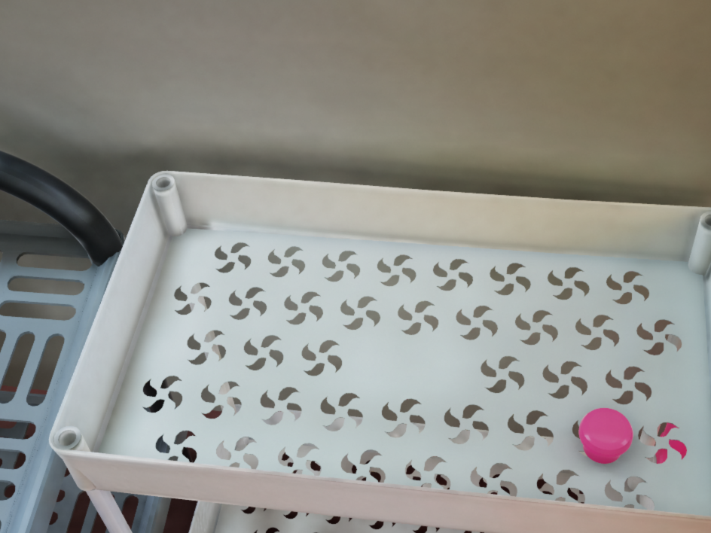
- more remote of the surface at column 115, row 437 and the surface at column 258, row 519: The surface at column 258, row 519
- lens-to-surface at column 193, row 356 distance: 0.65 m
- measured distance the surface at column 366, row 242 to the surface at column 437, row 217: 0.05 m
- true distance the surface at column 204, row 208 to the surface at column 258, row 519: 0.32 m
- the surface at column 548, row 290 z-depth: 0.66 m
